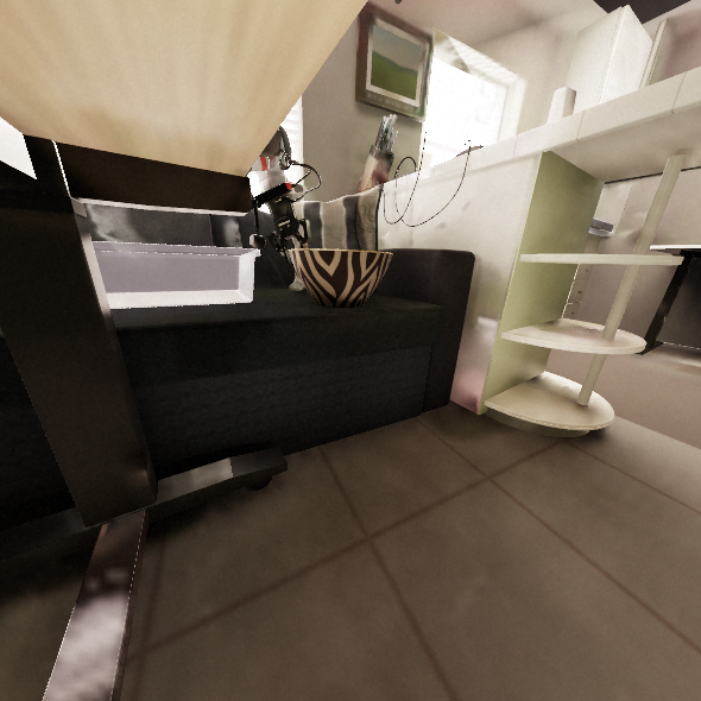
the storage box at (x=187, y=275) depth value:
63.5 cm.
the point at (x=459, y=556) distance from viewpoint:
53.2 cm.
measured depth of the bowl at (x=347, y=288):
67.4 cm.
